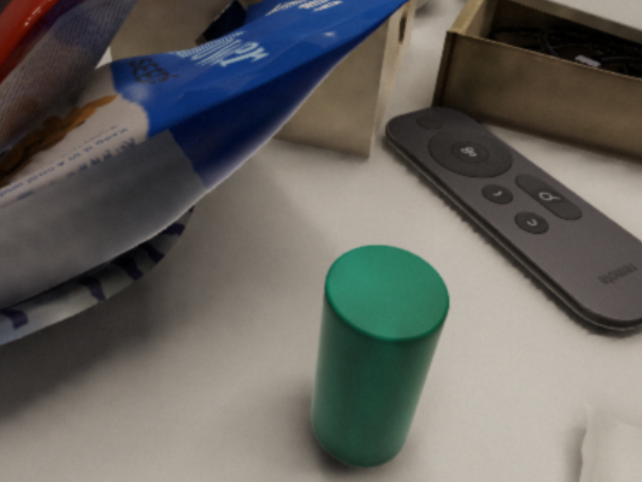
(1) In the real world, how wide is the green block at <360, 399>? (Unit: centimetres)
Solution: 2.8 centimeters
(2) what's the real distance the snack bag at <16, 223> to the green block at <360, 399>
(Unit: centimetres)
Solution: 9.2 centimeters
